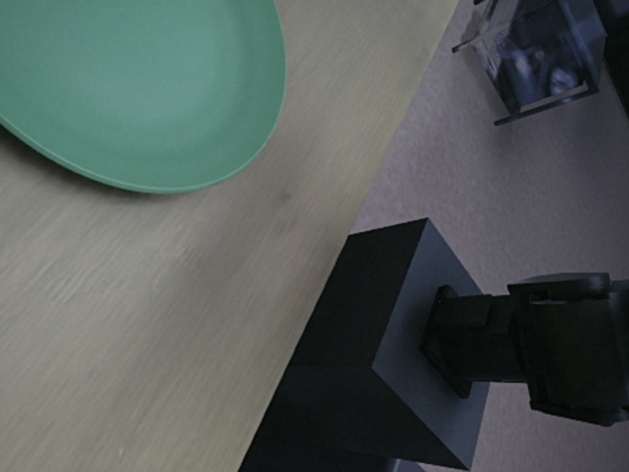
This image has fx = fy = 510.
Say the depth of the spot at pixel (x=0, y=327).
Answer:
Around 7.3 in
Depth to the spot at pixel (x=7, y=152), please.
Answer:
Around 7.8 in
As seen in the photo, which lies farther from the camera: the spot at pixel (x=1, y=185) or the spot at pixel (x=336, y=177)?
Answer:
The spot at pixel (x=336, y=177)
For this image, is the spot at pixel (x=300, y=341) less than 40 in away from the camera?
Answer:
Yes
How far is the spot at pixel (x=300, y=341) from the spot at pixel (x=402, y=8)?
Answer:
Around 11.4 in
Camera distance of the spot at pixel (x=402, y=8)?
Answer:
Around 17.2 in
